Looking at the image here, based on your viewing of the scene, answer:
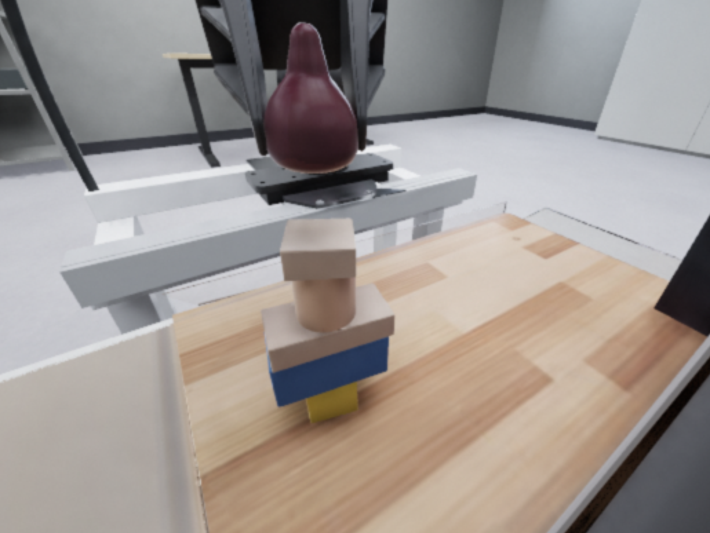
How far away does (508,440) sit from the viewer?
167mm

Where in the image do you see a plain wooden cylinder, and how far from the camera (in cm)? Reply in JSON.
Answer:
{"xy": [335, 309], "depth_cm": 13.7}

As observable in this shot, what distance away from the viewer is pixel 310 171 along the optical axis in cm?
10.1

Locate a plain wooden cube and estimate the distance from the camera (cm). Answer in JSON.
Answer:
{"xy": [320, 241], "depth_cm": 12.4}

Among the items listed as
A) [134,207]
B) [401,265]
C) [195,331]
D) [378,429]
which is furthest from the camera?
[134,207]

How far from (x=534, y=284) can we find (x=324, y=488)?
23.0 cm

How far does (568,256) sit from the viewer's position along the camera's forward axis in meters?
0.31

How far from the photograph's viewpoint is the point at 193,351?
0.751 ft

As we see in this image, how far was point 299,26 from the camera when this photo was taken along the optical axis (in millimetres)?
88

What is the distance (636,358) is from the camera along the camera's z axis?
20.4cm

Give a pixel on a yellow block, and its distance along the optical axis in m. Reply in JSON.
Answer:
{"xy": [332, 400], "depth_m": 0.175}

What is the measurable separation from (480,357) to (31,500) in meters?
0.24

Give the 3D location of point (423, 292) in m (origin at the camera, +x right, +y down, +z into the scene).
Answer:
(0.062, 0.022, 0.271)

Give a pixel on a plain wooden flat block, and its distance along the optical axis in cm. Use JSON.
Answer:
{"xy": [294, 339], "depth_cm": 14.0}

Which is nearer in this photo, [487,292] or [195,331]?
[195,331]

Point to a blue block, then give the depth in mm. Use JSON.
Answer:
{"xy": [335, 365], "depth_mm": 157}

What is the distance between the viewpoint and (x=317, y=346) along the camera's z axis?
0.474 feet

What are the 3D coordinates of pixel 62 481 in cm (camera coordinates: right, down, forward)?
(-13.7, 10.2, 16.7)

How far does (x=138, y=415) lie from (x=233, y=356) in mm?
56

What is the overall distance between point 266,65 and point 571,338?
0.855ft

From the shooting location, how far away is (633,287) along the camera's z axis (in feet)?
0.87

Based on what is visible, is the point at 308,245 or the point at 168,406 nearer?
the point at 308,245
